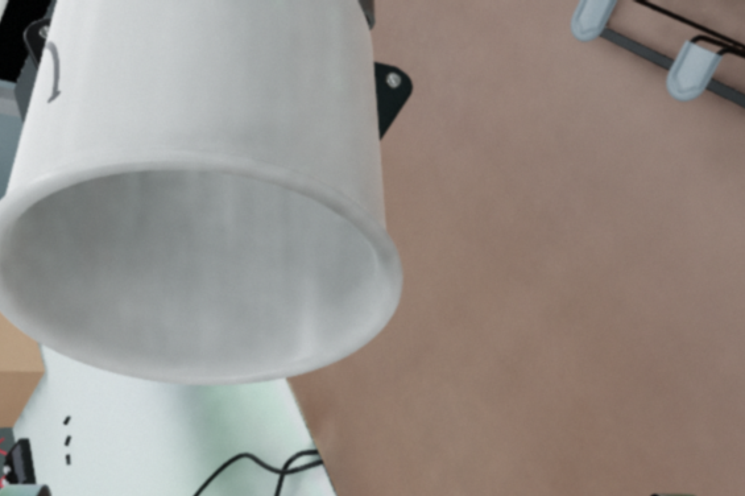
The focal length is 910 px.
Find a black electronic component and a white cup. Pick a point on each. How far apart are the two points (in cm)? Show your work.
Black electronic component: at (20, 454), depth ≈ 134.8 cm
White cup: at (218, 251), depth ≈ 27.2 cm
Gap across the image ≈ 53.3 cm
Depth gap = 134.8 − 27.2 = 107.6 cm
Total distance = √(gap across the image² + depth gap²) = √(53.3² + 107.6²) = 120.1 cm
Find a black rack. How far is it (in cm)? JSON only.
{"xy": [683, 71], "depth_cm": 42.9}
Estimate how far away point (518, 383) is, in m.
0.67
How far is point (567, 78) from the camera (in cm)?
66.0
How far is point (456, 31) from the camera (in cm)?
74.9
